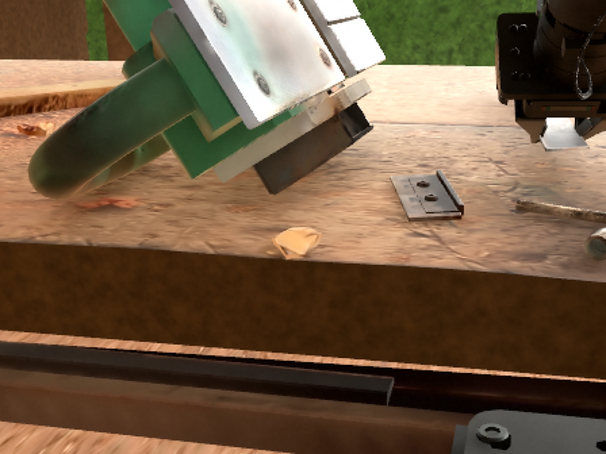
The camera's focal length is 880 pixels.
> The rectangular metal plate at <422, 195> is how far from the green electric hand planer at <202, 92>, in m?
0.173 meters
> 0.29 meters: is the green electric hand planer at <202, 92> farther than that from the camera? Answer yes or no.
yes
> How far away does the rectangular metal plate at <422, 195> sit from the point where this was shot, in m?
0.566 meters
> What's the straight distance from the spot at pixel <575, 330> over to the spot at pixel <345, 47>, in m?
0.297 meters
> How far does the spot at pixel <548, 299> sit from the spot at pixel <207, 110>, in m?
0.202 meters
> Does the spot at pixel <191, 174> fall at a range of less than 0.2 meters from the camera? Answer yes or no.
no
